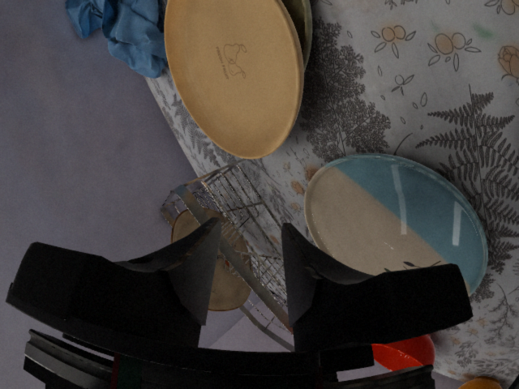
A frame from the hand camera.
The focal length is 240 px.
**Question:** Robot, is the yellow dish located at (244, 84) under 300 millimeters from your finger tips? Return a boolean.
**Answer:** true

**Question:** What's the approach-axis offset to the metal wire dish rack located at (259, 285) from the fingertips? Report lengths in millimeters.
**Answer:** 11 millimeters

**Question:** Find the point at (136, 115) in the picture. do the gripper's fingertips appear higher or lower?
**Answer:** lower

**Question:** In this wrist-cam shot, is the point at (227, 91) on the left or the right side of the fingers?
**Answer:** left

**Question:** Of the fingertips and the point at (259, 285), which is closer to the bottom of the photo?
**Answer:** the point at (259, 285)

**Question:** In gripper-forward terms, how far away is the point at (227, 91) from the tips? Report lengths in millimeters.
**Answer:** 158 millimeters

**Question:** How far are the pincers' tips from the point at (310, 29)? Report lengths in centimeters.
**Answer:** 13.5 centimeters

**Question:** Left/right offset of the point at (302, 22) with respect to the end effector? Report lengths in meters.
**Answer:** 0.034 meters right

